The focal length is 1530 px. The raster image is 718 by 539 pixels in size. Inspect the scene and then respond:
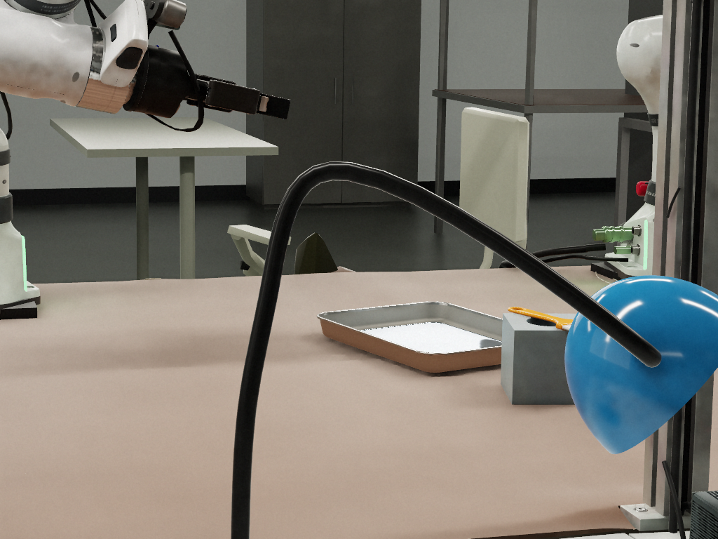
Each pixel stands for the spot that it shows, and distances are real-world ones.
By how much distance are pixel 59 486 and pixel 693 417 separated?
543mm

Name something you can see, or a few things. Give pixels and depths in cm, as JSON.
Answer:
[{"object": "blue lamp", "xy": [639, 344], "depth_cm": 82.6}, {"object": "metal tray", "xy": [420, 342], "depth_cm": 190.6}, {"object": "brush", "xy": [562, 323], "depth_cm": 161.6}]

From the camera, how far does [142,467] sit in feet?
4.56

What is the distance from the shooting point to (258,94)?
1.67 m

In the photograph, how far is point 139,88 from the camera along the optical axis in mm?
1646

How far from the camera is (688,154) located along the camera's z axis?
1.19 m

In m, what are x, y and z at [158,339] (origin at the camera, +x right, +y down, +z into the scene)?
(-0.250, 0.087, 1.913)

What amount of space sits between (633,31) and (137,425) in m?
1.06

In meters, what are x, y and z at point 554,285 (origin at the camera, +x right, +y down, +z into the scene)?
(0.106, 0.009, 0.828)

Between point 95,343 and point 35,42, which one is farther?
point 95,343

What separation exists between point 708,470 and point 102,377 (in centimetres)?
74.1

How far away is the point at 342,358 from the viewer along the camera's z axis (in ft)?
5.99

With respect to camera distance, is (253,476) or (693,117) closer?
(693,117)

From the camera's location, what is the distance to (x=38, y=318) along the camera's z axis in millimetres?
2024

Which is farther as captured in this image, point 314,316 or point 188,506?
point 314,316

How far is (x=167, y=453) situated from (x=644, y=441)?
0.46m

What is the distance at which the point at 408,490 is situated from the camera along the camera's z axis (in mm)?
1332

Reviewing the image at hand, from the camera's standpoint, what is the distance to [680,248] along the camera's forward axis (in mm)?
1211
